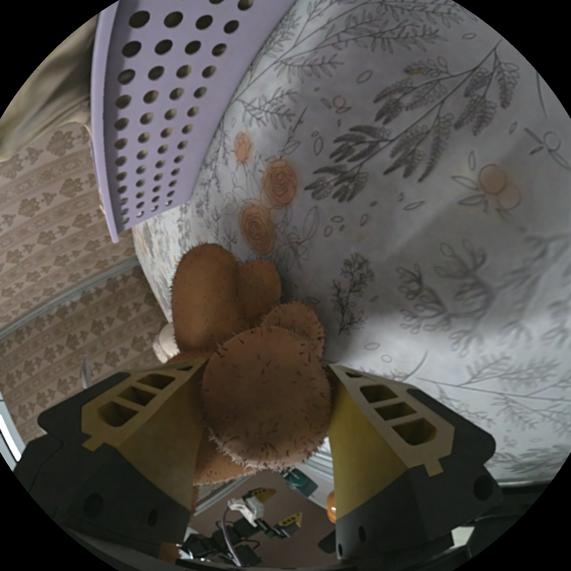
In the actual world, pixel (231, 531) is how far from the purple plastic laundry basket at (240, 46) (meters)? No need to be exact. about 0.70 m
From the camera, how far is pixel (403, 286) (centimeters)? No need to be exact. about 9 cm
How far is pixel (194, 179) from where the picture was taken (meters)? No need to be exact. about 0.18 m
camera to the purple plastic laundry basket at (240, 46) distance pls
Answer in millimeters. about 69 mm
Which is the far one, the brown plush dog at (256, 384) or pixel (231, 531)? pixel (231, 531)
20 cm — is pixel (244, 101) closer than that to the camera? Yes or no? yes
